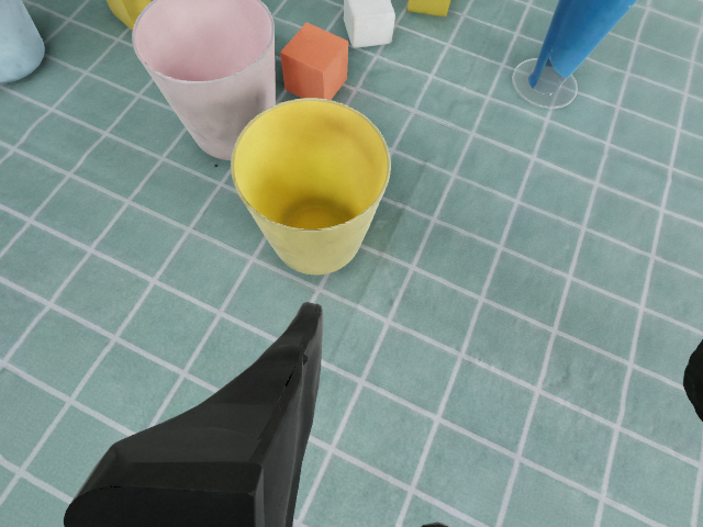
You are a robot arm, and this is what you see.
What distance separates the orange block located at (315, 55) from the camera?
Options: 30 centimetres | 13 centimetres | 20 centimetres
30 centimetres
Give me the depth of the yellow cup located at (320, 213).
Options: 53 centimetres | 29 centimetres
29 centimetres
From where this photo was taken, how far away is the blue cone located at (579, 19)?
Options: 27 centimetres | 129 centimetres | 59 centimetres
27 centimetres
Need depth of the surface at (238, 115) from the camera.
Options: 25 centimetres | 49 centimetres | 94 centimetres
25 centimetres
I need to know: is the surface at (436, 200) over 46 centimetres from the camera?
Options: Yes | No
No
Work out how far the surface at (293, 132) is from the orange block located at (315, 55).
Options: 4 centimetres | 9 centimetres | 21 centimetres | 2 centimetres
9 centimetres
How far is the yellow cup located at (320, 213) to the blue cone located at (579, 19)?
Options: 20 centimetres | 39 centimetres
20 centimetres
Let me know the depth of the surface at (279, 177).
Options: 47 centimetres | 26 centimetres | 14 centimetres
26 centimetres
